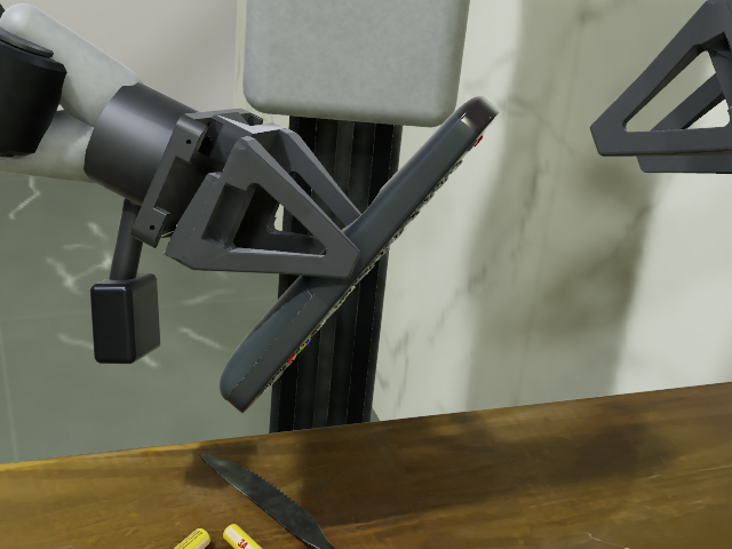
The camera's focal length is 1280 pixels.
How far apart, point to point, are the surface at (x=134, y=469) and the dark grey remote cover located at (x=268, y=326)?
16.2 centimetres.

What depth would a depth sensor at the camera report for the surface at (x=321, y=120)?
113.8 centimetres.

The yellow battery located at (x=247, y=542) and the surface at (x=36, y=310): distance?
175.5 centimetres.

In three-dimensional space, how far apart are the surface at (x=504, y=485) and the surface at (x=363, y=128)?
47.0 centimetres.

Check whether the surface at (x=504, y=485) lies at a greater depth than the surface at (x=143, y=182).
Yep.

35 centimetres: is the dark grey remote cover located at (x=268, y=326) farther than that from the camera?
Yep.

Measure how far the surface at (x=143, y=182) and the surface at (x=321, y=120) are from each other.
52.1 centimetres.

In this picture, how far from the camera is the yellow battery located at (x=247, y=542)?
67.6 centimetres.

